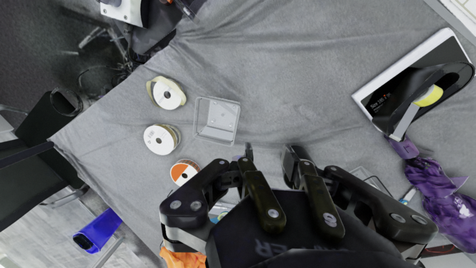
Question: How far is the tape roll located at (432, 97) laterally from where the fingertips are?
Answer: Right: 12.8in.

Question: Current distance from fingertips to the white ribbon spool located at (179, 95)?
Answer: Approx. 13.1in.

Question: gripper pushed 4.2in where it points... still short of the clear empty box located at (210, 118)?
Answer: Yes.

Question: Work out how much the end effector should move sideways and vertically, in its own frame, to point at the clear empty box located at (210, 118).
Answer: Left: 4.6in, down: 1.1in.

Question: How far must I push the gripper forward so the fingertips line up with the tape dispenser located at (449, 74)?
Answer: Approx. 6.4in.

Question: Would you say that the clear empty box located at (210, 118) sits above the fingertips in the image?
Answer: Yes.

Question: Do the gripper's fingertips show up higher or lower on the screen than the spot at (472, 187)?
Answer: Higher.

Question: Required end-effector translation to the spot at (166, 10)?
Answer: Left: 8.4in, up: 8.9in, forward: 11.3in.

